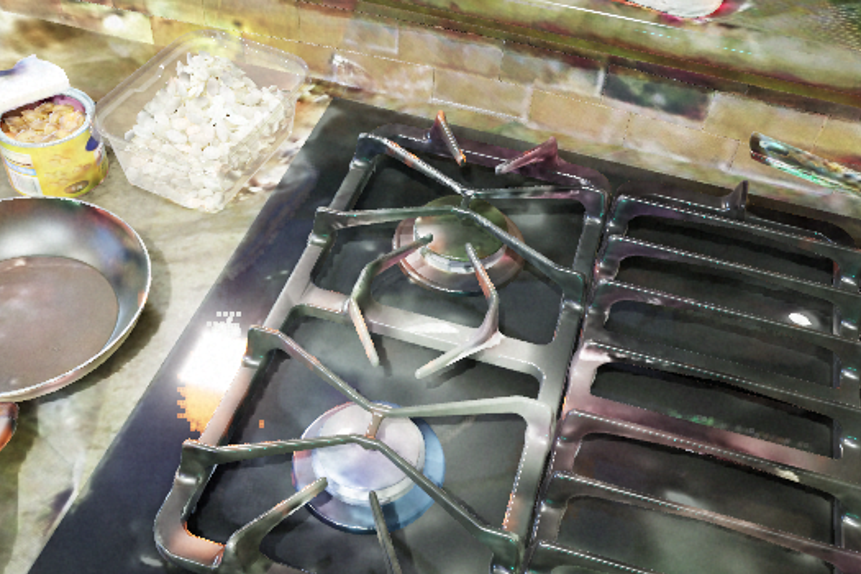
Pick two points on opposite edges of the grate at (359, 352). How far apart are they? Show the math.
Actual span ~ 22.3 cm
Endpoints: (251, 326), (559, 402)
Span in the image = sqrt((559 - 251)**2 + (402 - 326)**2) = 317 px
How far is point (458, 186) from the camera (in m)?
0.769
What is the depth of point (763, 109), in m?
0.853
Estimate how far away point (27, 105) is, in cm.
82.3
